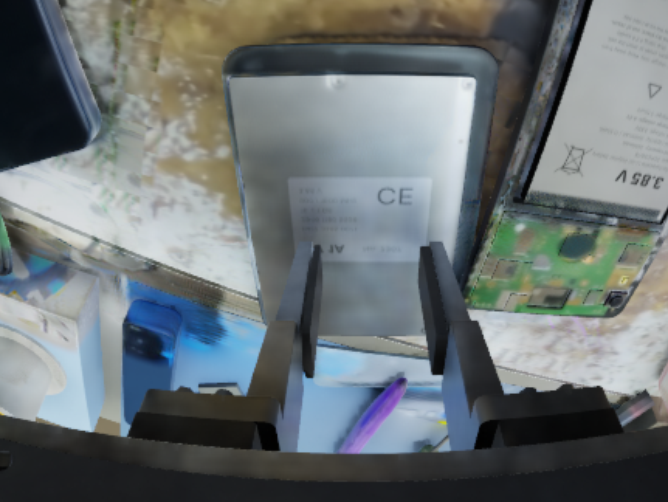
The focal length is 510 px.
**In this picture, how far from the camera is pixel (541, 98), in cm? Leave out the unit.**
13.4

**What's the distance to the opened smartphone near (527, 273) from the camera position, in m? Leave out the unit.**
0.175

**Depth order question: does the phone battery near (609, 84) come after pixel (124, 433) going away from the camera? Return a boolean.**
False

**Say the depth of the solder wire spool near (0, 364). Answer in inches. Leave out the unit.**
7.1

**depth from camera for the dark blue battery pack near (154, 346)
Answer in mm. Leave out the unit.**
205

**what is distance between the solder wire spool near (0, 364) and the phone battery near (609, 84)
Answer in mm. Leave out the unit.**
245

